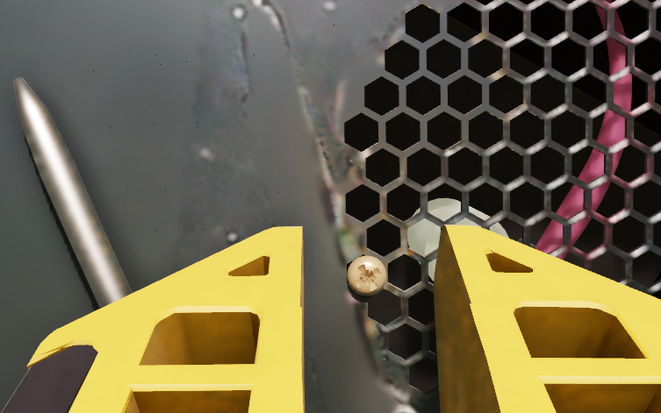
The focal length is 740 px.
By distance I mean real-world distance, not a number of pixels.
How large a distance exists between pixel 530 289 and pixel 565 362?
1.3 cm

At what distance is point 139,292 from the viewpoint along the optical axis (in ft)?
0.262

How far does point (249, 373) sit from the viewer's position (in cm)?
6.7

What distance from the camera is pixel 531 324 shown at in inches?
3.17

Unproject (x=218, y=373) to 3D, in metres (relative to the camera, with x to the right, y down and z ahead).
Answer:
(-0.010, 0.015, 0.067)

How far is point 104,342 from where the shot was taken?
7.1cm

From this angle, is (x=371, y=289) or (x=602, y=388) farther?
(x=371, y=289)

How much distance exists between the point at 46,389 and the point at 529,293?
0.049 metres

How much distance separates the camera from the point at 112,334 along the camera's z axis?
73 mm

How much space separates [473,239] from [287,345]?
31 mm

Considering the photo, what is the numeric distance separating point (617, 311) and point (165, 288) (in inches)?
1.88

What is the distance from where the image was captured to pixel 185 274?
0.083m

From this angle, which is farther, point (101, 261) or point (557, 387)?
point (101, 261)

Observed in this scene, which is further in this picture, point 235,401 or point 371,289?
point 371,289

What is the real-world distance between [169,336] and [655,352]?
48 millimetres

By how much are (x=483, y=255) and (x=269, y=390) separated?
34 millimetres

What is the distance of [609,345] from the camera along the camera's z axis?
0.078 metres

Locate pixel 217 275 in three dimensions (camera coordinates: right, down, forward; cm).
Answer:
(-1.3, 0.8, 8.3)

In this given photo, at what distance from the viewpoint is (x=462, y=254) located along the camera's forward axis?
88 millimetres

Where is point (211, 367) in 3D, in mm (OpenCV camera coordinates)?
(-11, 15, 68)

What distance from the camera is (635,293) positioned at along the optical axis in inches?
3.15
